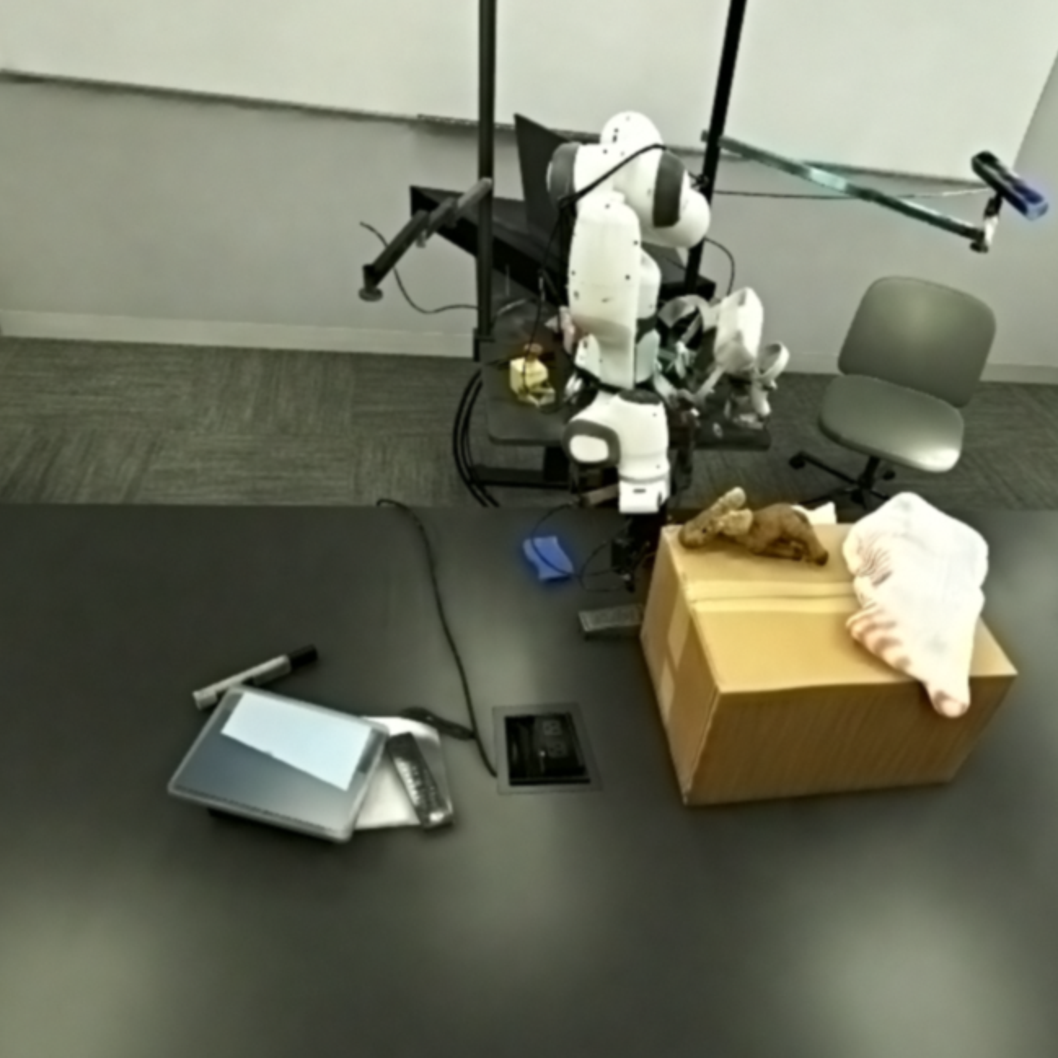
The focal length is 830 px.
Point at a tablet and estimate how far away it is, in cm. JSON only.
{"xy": [297, 755], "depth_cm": 116.9}
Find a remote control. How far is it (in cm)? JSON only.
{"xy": [431, 799], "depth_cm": 119.9}
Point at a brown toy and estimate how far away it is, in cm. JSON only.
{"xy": [727, 527], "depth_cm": 126.4}
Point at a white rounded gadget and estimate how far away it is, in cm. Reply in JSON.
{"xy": [731, 354], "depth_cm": 168.2}
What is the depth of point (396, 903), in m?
1.10
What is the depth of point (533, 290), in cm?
214.1
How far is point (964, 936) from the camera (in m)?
1.19
